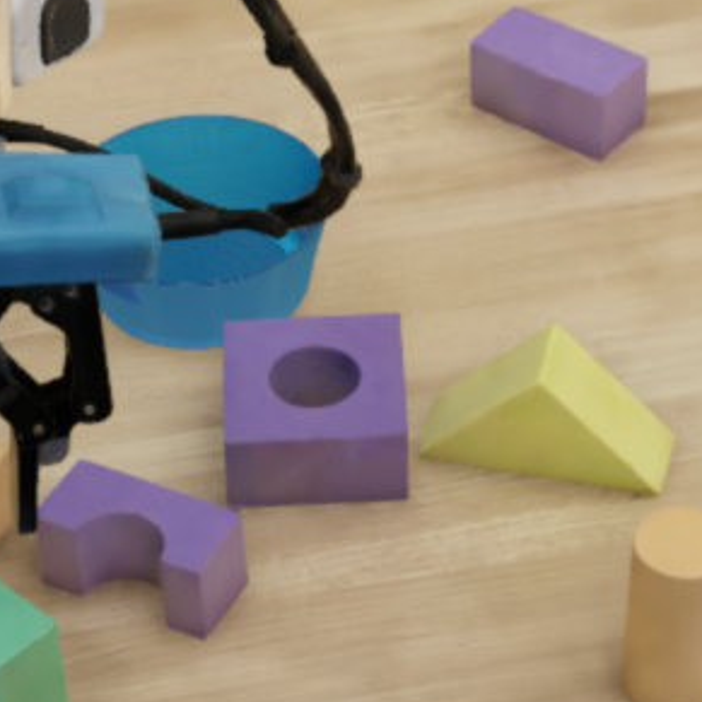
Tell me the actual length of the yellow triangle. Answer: 89 mm
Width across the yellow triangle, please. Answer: 61 mm
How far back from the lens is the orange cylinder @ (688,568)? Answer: 1080 mm
